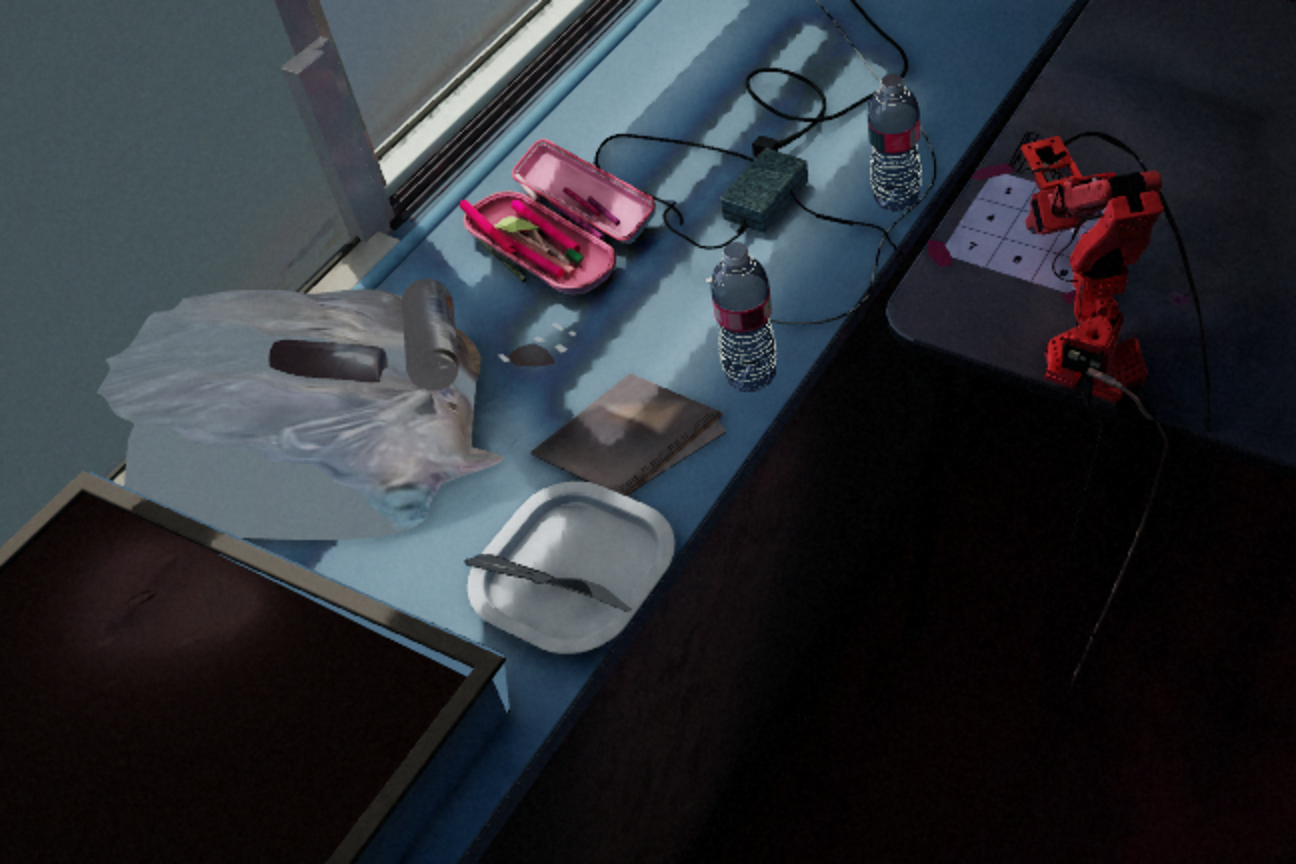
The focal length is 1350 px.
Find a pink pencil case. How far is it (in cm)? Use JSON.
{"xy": [609, 215], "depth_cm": 177.7}
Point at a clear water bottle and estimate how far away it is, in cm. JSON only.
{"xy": [743, 299], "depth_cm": 146.7}
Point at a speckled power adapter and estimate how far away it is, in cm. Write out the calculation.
Location: (767, 187)
Edge pixels: (734, 223), (795, 156)
Apparent size = √((795 - 734)² + (223 - 156)²) = 91 px
Real size ≈ 12.8 cm
Distance from the camera = focal length × real size / apparent size = 1350 × 12.8 / 91 = 189.9 cm
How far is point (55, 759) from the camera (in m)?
1.24
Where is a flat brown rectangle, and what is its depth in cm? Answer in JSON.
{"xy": [663, 427], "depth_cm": 155.5}
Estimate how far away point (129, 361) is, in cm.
151.3
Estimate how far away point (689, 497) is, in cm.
149.5
